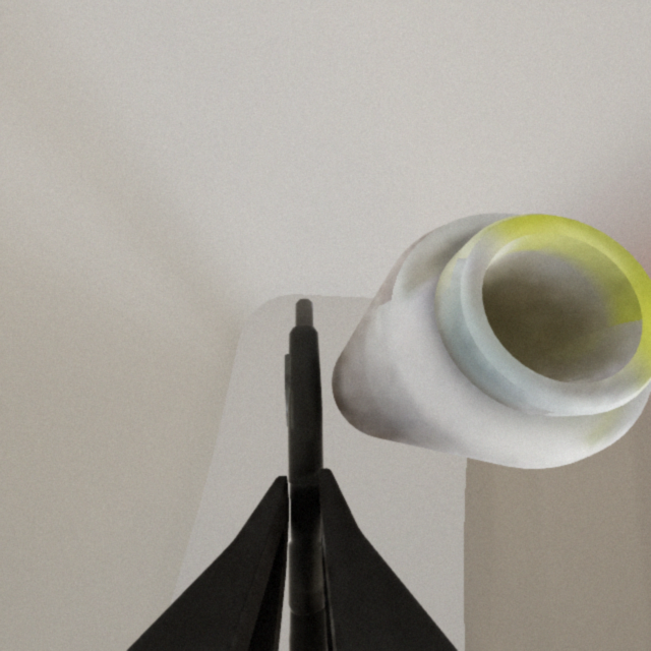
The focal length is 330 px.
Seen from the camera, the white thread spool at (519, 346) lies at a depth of 6.3 centimeters.
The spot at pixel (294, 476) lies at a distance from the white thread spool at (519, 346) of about 7.8 centimeters.
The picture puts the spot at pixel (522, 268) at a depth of 5.0 centimeters.
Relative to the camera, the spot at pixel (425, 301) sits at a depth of 4.5 centimeters.
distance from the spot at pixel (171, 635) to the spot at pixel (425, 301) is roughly 6.1 centimeters
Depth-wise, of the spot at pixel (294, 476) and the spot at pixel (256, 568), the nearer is the spot at pixel (256, 568).
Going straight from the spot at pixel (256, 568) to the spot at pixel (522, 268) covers 7.1 centimeters.
